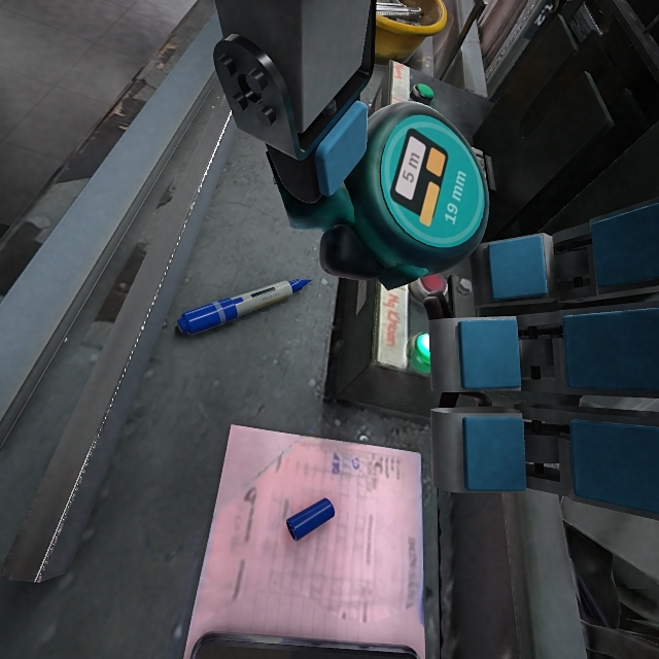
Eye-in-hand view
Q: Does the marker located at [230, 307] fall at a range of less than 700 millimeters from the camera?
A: yep
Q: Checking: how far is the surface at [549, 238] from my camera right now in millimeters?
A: 139 millimeters
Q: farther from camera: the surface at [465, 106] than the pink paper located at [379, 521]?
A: yep
